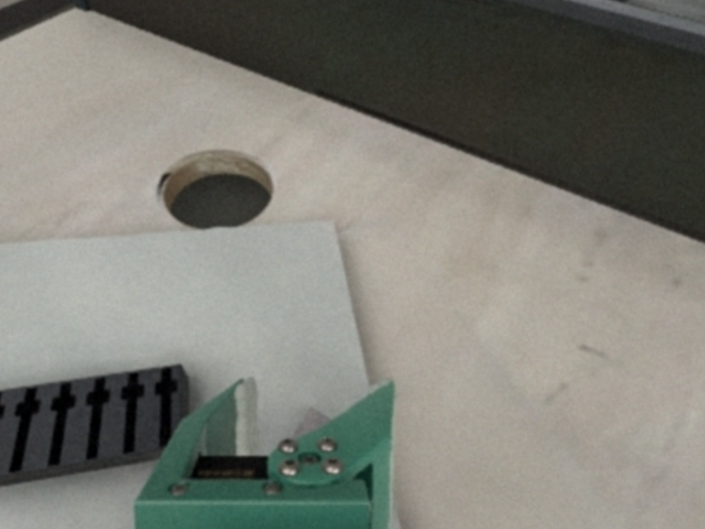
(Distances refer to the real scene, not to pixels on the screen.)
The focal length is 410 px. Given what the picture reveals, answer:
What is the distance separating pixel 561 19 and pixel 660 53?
0.056 m

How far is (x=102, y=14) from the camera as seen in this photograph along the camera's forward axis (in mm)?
436

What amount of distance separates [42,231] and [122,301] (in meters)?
0.100

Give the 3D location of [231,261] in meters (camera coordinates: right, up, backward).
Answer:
(-0.076, 0.001, -0.240)

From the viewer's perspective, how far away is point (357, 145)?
34.5 cm

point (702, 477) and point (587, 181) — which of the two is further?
point (587, 181)

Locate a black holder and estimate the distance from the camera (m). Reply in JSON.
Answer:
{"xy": [92, 423], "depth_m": 0.160}

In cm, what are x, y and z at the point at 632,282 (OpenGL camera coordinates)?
(17.7, -1.3, -29.0)

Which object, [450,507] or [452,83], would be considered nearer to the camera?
[450,507]

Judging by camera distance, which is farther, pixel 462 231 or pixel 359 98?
pixel 359 98

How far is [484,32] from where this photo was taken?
0.951ft

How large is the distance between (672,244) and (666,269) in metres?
0.026

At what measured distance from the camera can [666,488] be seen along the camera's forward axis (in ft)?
0.694

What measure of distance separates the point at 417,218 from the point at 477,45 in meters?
0.121

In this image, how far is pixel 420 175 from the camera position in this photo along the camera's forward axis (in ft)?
1.086

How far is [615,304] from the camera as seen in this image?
277 millimetres

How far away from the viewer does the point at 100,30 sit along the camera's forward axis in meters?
0.416

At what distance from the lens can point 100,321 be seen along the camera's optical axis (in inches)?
8.03
